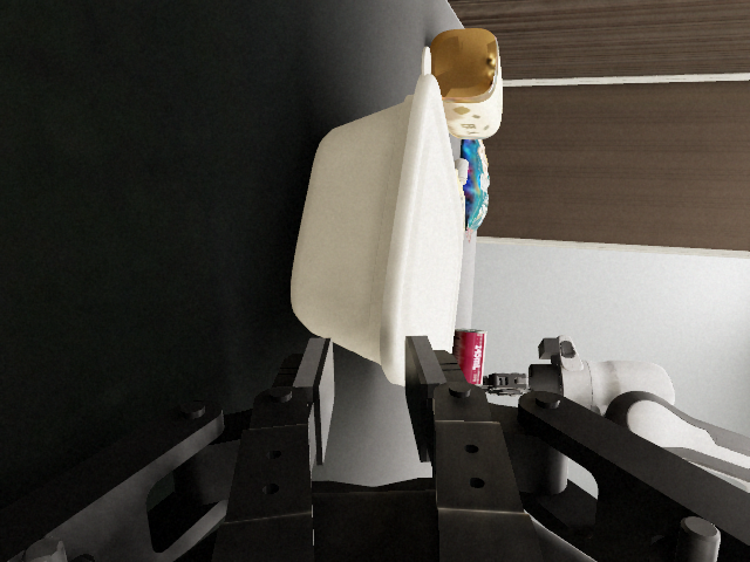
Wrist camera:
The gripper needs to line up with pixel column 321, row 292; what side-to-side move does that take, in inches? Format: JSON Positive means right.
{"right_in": -0.7}
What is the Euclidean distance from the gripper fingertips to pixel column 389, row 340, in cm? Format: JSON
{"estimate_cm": 1.5}
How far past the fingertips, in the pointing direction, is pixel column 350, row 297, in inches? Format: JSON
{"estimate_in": 1.2}
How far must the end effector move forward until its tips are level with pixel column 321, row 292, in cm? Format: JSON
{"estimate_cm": 3.8}
